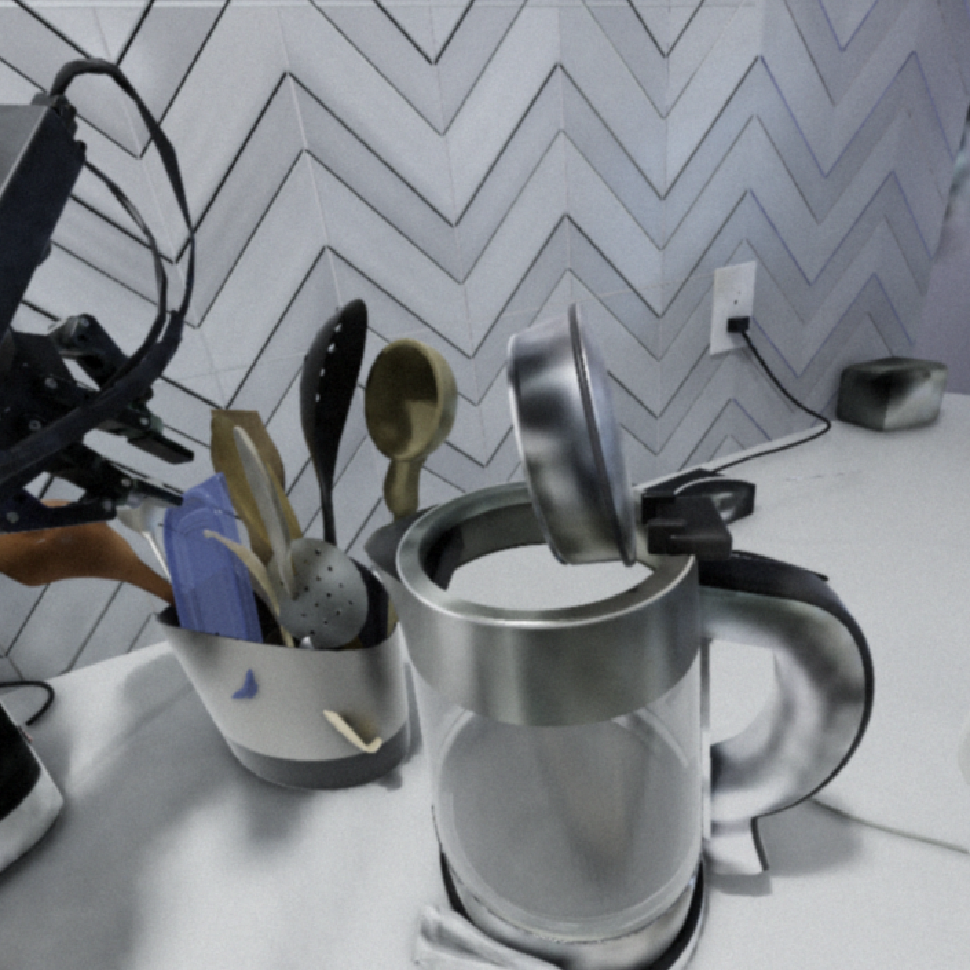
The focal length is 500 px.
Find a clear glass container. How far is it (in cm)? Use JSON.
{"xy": [607, 852], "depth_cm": 20.8}
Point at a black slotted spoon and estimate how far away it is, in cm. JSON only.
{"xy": [348, 340], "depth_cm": 31.5}
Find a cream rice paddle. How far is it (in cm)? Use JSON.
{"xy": [260, 577], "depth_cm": 33.2}
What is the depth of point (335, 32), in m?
0.47
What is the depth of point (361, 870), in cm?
33.3
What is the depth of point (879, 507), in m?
0.64
